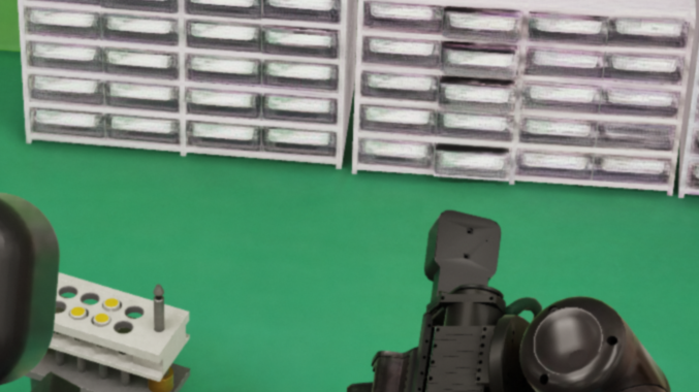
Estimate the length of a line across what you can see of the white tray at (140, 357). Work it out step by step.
Physical size ≈ 6.7 cm
Edges: (106, 365), (128, 293)
Apparent size = √((128 - 106)² + (365 - 293)²) = 75 px
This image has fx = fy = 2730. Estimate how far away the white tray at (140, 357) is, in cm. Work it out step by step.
Depth = focal length · physical size / apparent size = 2730 · 6.7 / 75 = 243.9 cm
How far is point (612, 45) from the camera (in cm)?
266.5
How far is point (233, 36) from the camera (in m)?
2.693
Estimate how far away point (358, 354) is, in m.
2.578
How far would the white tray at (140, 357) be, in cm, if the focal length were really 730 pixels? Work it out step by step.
Depth = focal length · physical size / apparent size = 730 · 6.7 / 75 = 65.2 cm
